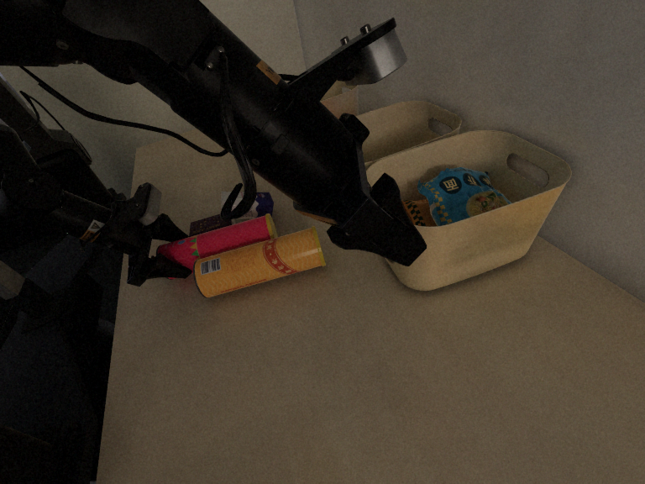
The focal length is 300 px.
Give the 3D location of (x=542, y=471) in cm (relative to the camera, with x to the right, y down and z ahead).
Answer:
(21.1, 22.0, 28.9)

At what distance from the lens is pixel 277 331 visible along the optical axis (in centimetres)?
45.0

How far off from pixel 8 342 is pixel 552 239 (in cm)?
89.3

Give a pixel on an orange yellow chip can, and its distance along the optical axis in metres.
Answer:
(296, 247), 0.480 metres

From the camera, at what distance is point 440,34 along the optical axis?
0.52 m

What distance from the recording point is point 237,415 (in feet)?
1.23

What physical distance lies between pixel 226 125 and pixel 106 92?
113.3 cm

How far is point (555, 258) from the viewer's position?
456mm

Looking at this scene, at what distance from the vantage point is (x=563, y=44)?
1.168 ft

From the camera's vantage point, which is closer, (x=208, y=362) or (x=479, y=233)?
(x=479, y=233)

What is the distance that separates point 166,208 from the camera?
75.8 cm

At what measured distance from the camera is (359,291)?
47.6cm

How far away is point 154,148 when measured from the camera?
106.9 cm

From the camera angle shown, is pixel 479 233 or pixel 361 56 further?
pixel 479 233

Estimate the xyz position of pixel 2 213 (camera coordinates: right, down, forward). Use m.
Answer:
(-0.415, -0.038, 0.390)

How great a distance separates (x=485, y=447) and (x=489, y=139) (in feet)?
1.39

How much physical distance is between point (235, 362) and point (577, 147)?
538 millimetres

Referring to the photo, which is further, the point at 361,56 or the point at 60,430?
the point at 60,430
